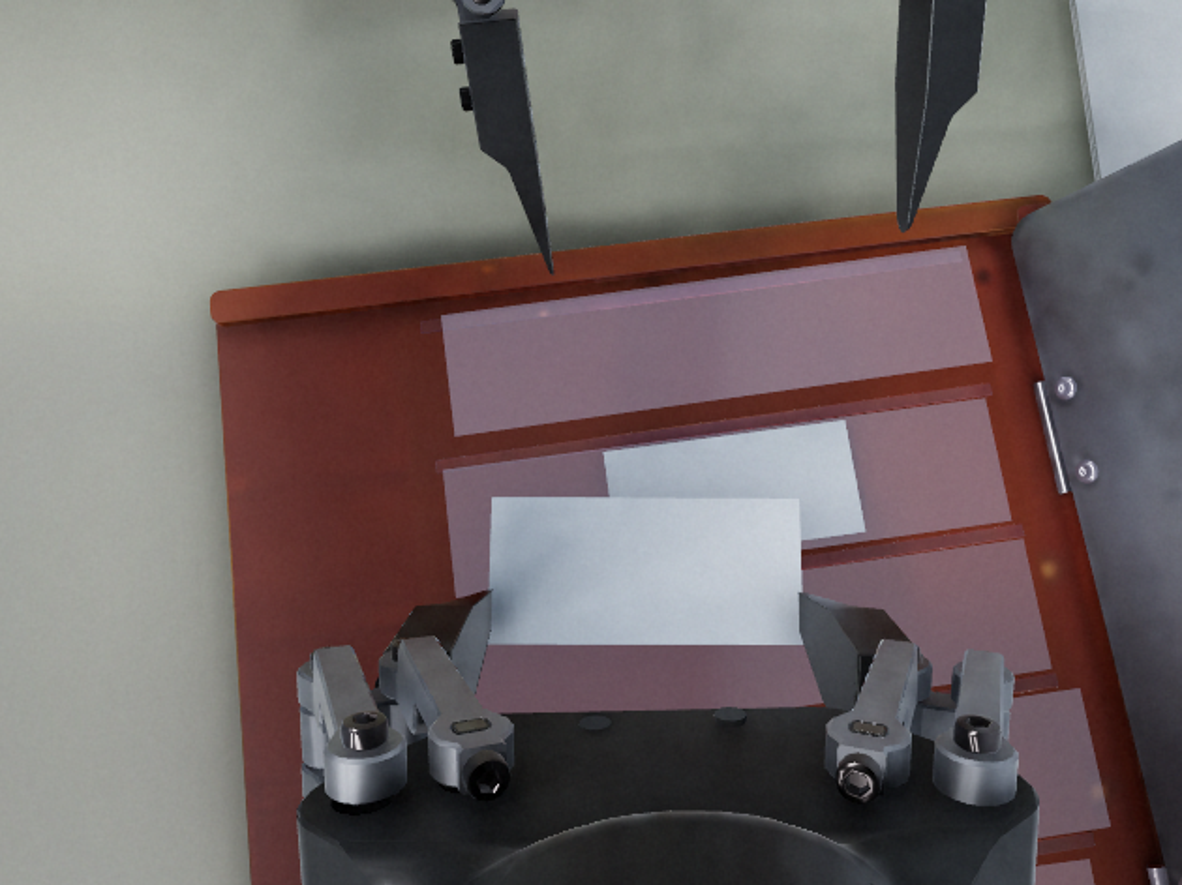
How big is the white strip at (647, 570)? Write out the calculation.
True size ≈ 7.6 cm
Opposite edges: (490, 570), (801, 570)
Size in the image = 801 - 490 = 311 px
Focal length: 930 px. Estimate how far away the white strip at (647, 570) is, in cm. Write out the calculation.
Depth = focal length · true size / size in the image = 930 · 7.6 / 311 = 22.7 cm
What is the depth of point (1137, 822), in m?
0.273
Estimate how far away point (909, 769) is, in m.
0.120
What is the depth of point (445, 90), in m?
0.328
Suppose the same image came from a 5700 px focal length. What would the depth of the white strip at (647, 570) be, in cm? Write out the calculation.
Depth = focal length · true size / size in the image = 5700 · 7.6 / 311 = 139.3 cm
